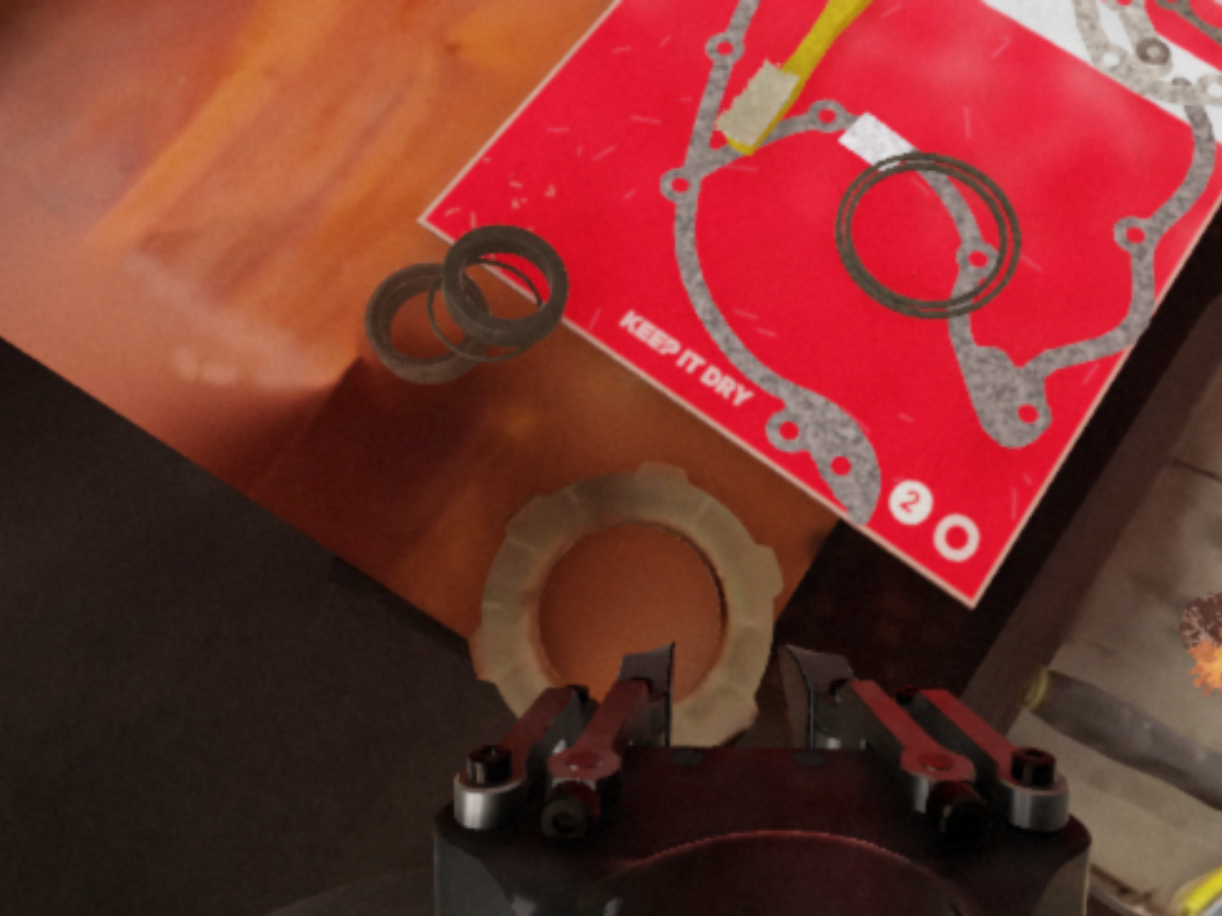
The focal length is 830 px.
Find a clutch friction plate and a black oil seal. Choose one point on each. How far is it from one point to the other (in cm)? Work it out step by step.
Clutch friction plate: at (743, 578), depth ≈ 26.3 cm
Black oil seal: at (533, 244), depth ≈ 27.7 cm
Offset in the image plane ≈ 13.1 cm
Depth offset = 27.7 - 26.3 = 1.4 cm
Straight-line distance = √(offset in the image plane² + depth offset²) = √(13.1² + 1.4²) = 13.2 cm
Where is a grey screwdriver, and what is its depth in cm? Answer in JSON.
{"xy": [1120, 739], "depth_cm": 31.6}
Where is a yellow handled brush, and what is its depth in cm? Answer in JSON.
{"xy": [776, 84], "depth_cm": 29.5}
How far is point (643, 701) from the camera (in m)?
0.154
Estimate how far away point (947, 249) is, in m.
0.294
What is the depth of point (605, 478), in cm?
27.1
